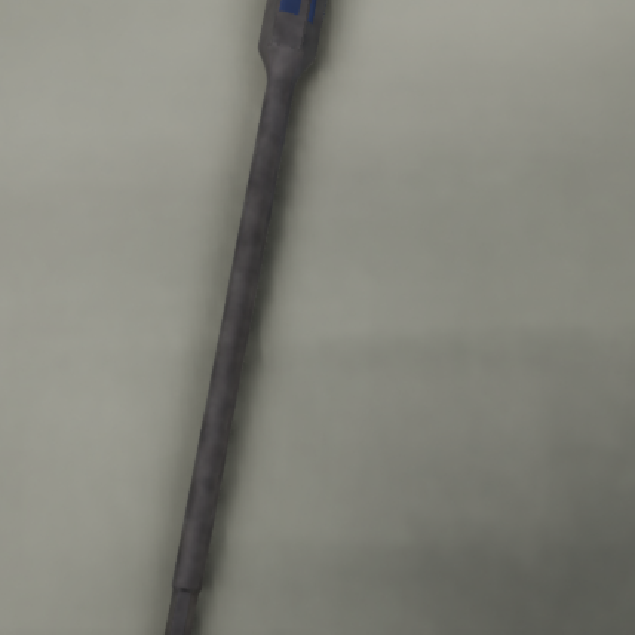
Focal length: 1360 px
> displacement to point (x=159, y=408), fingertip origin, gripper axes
0.013 m to the left, then 0.029 m down, then 0.042 m forward.
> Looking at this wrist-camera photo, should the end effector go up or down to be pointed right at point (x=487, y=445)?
Down.
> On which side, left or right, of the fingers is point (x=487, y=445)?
Right.
